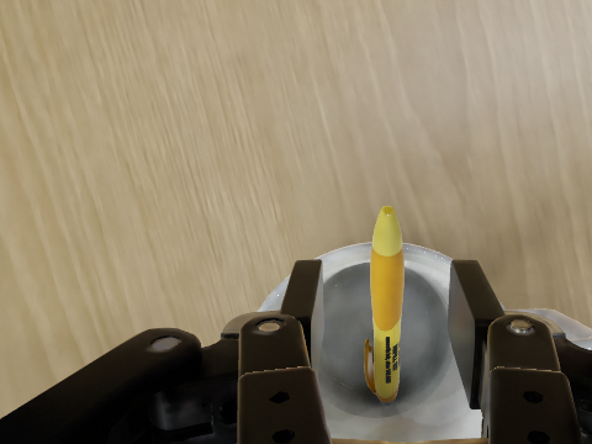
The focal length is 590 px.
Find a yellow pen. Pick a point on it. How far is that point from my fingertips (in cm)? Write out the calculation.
Where the fingertips would meet: pixel (385, 291), depth: about 16.1 cm
Yellow pen: pixel (386, 354), depth: about 22.2 cm
Ahead = object depth - fingertip depth = 22.2 - 16.1 = 6.1 cm
Right of the fingertips: about 0.3 cm
Down from the fingertips: about 3.1 cm
Distance = sqrt(ahead^2 + right^2 + down^2) = sqrt(6.1^2 + 0.3^2 + 3.1^2) = 6.8 cm
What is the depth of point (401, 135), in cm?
27.4
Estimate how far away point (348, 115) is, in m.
0.273
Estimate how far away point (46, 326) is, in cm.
27.8
